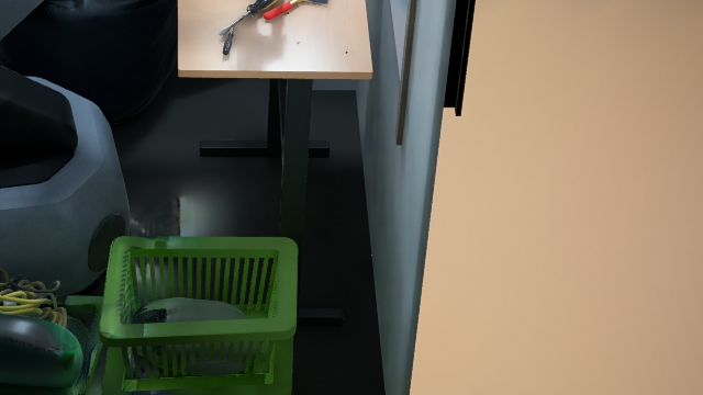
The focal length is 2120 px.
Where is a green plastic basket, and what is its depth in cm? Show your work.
Location: (118, 300)
Edge pixels: (101, 315), (296, 315)
Apparent size = 296 − 101 = 195 px
Actual size ≈ 38.3 cm
Depth = focal length × actual size / apparent size = 2120 × 38.3 / 195 = 416.4 cm
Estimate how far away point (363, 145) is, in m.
5.088
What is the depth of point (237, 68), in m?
4.070
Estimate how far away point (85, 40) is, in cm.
485.1
